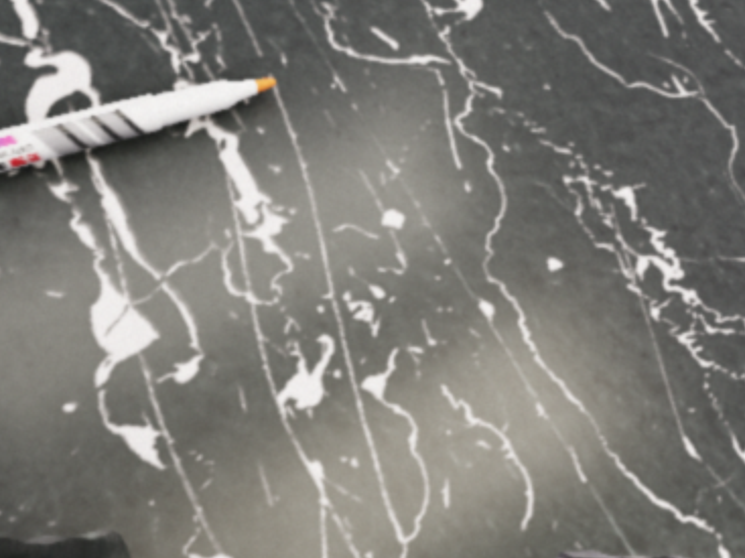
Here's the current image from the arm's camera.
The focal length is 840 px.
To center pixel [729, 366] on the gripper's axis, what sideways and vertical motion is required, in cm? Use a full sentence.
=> The in-plane displacement from the gripper axis to pixel [729, 366] amounts to 10.9 centimetres right and 6.1 centimetres down.
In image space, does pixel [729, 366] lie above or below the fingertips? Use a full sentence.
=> In the image, pixel [729, 366] is above the fingertips.
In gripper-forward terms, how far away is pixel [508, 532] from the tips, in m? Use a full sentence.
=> Along where the gripper points, the separation between its tips and pixel [508, 532] is 0.085 metres.
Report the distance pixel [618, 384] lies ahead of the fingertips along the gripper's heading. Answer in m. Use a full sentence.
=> In the pointing direction, the distance still to close between the jaws and pixel [618, 384] is 0.121 metres.
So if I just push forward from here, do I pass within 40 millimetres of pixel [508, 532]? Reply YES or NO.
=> NO
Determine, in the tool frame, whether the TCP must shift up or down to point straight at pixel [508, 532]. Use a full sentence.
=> To aim directly at pixel [508, 532], the end effector must shift, in its own frame, down.
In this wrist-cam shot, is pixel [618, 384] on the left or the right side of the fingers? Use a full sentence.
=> Horizontally, pixel [618, 384] is offset from the gripper to the right.
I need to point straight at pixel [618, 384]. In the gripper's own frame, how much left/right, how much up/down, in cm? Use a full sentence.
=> Aligning the claw with pixel [618, 384] in the tool frame takes 7.4 centimetres right and 6.0 centimetres down.
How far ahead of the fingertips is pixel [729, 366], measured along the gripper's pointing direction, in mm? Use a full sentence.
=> Ignoring sideways offset, pixel [729, 366] is ahead of the fingertips along the gripper's pointing direction by 131 millimetres.
